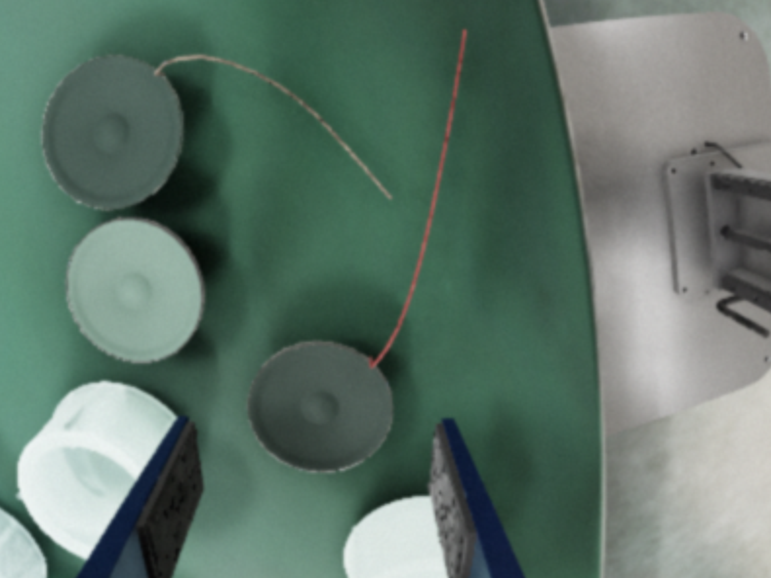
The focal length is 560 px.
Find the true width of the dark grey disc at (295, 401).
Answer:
The dark grey disc at (295, 401) measures 51 mm across.
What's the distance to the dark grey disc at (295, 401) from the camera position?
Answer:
Measured from the camera, the dark grey disc at (295, 401) is 196 mm away.
